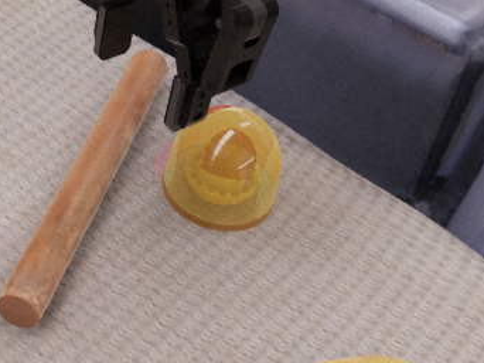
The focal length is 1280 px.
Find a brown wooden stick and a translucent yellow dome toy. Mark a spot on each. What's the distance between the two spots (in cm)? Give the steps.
Brown wooden stick: pixel (128, 112), depth ≈ 81.6 cm
Translucent yellow dome toy: pixel (215, 168), depth ≈ 76.2 cm
Offset across the image ≈ 6.0 cm
Depth offset = 81.6 − 76.2 = 5.4 cm
Total distance = √(offset across the image² + depth offset²) = √(6.0² + 5.4²) = 8.1 cm
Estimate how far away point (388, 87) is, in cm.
97.5
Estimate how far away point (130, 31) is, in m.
0.732
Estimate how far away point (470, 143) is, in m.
1.019
